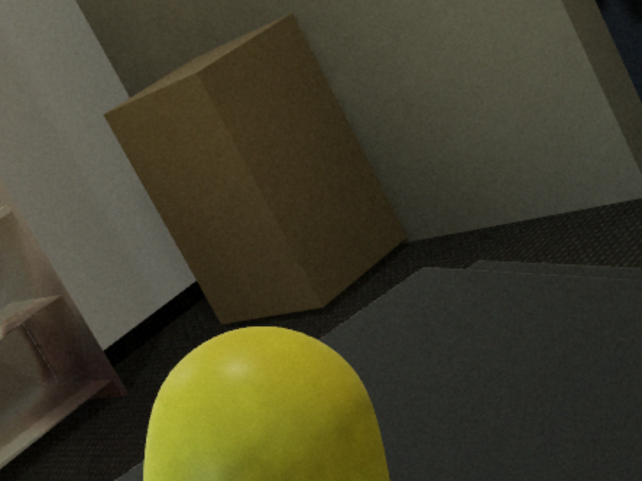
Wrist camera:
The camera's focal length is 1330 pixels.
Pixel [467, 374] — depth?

Roughly 425 millimetres.

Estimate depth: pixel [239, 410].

Roughly 142 millimetres.

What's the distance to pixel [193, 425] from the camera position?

Roughly 143 millimetres.

